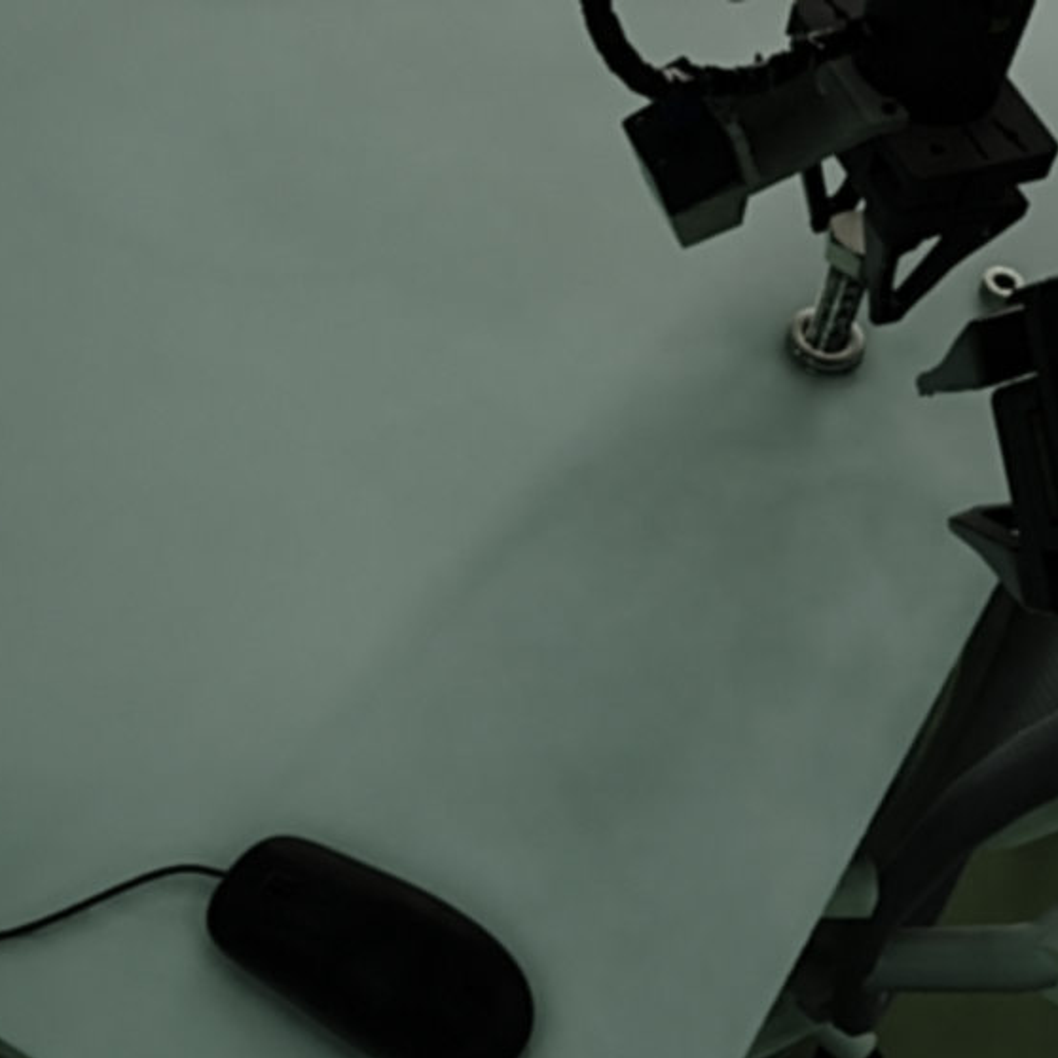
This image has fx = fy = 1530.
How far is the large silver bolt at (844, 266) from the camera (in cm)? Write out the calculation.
Physical span ≈ 6.5 cm
Opposite edges: (828, 354), (855, 210)
Apparent span = √((855 − 828)² + (354 − 210)²) = 147 px
Depth = focal length × physical span ÷ apparent span = 1530 × 6.5 ÷ 147 = 67.7 cm
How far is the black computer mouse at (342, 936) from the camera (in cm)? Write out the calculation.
Physical span ≈ 11.1 cm
Opposite edges: (233, 864), (521, 1055)
Apparent span = √((521 − 233)² + (1055 − 864)²) = 346 px
Depth = focal length × physical span ÷ apparent span = 1530 × 11.1 ÷ 346 = 49.1 cm
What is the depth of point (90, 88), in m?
0.701
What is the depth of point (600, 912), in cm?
52.4
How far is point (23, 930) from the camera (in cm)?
48.8
